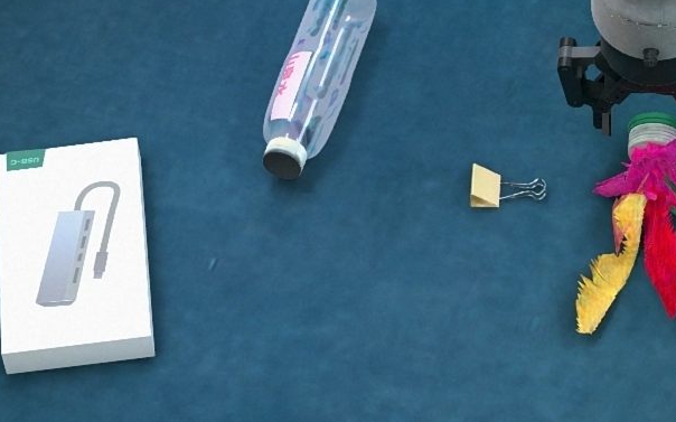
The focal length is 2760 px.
**Question:** Estimate the true distance between the yellow binder clip at (487, 197) and the white box at (76, 234).
A) 0.31 m
B) 0.55 m
**Answer:** A

**Question:** The surface at (440, 64): more than 4.4 m from the lens or not?
A) Yes
B) No
**Answer:** B

**Question:** i need the depth for the surface at (41, 150)
A) 0.92 m
B) 2.09 m
C) 1.39 m
**Answer:** B

**Question:** The surface at (218, 352) is how far from the colourful feathery toy at (646, 139)?
A) 0.59 m
B) 0.21 m
C) 0.98 m
D) 0.35 m
**Answer:** D

**Question:** I need to know: is the yellow binder clip at (487, 197) over 1 m from the camera?
A) No
B) Yes
**Answer:** B

**Question:** what depth is the colourful feathery toy at (646, 139) at
A) 3.70 m
B) 2.04 m
C) 12.20 m
D) 6.72 m
**Answer:** B

